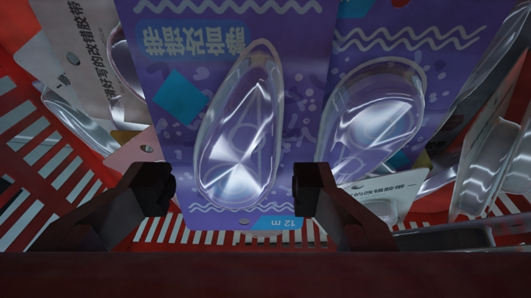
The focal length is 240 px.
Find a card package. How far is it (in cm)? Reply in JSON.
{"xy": [484, 143], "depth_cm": 14.6}
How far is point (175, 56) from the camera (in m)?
0.090
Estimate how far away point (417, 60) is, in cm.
9.6
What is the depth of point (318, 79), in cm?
9.6
